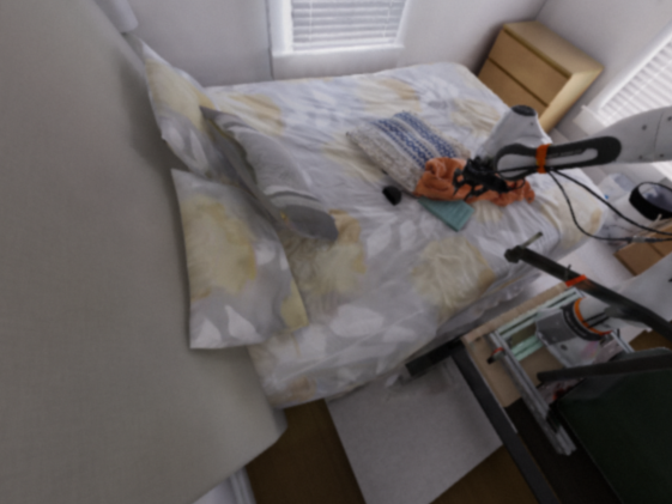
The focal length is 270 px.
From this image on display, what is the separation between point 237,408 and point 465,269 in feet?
3.115

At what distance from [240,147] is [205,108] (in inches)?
10.77

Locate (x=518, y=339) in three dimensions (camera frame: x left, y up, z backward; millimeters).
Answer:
(-675, -321, -938)

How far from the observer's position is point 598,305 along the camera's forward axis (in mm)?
735

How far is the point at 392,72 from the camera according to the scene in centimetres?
184.7

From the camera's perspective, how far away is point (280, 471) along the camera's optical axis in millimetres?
1264

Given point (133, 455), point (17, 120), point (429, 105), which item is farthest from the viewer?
point (429, 105)

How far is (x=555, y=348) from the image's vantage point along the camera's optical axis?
875 millimetres

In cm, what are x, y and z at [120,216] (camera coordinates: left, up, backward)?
(45.9, 7.7, -62.1)

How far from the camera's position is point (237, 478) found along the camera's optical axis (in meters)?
1.110

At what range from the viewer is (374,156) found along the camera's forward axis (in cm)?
132.6

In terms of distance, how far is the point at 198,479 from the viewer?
18.16 inches

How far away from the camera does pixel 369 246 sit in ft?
3.646

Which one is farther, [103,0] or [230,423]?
[103,0]

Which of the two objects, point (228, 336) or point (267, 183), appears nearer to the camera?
point (228, 336)

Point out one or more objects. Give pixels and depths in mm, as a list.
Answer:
- grey striped pillow [273, 190]: 930 mm
- teal book [456, 220]: 1226 mm
- yellow floral pillow [194, 134]: 940 mm
- throw pillow [410, 147]: 1309 mm

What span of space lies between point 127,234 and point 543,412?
1.226 m

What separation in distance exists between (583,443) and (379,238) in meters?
0.945
